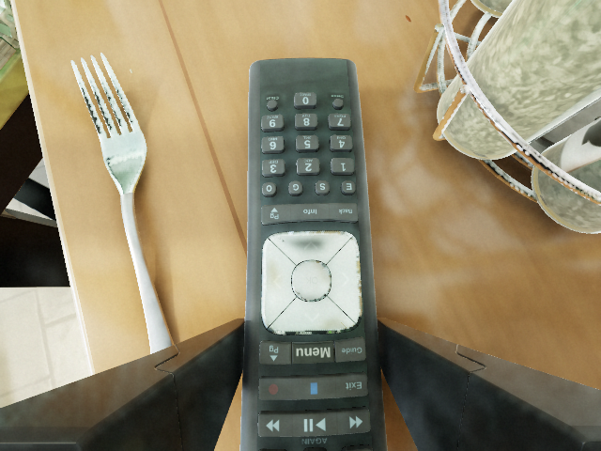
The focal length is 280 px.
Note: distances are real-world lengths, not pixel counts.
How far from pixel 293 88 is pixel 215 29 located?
8.8 cm

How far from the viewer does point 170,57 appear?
15.9 centimetres

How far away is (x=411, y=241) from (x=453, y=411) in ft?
0.28

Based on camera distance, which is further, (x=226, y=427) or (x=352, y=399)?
(x=226, y=427)

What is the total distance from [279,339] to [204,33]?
17.1 cm

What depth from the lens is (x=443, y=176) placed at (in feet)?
0.47

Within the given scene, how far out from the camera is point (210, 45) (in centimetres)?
16.1

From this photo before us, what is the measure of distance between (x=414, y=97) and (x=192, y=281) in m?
0.15

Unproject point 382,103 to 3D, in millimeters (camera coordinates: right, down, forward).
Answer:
(45, -66, 153)

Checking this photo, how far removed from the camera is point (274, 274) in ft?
0.32

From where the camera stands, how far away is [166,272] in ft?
0.44

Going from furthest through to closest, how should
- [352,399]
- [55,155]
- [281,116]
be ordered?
[55,155] > [281,116] > [352,399]

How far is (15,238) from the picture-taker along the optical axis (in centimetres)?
37.3

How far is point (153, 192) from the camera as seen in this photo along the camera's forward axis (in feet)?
0.47

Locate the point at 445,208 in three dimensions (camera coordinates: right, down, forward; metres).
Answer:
(0.072, -0.009, 0.140)

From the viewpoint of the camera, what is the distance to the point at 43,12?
0.17 metres

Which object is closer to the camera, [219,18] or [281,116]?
[281,116]
